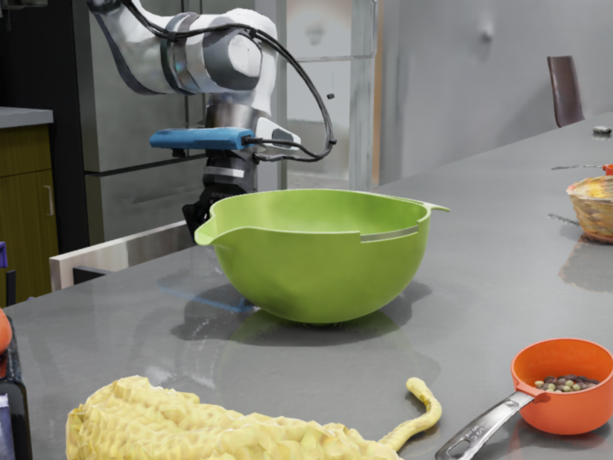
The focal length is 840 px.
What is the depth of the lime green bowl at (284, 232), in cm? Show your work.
Actual span ≈ 16.9 cm
Edges: (216, 255), (423, 255)
Apparent span = 423 - 216 = 207 px
Depth = focal length * actual span / apparent span = 840 * 16.9 / 207 = 68.6 cm
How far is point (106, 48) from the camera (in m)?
2.661
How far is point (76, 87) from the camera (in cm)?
267.9
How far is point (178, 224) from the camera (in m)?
1.268
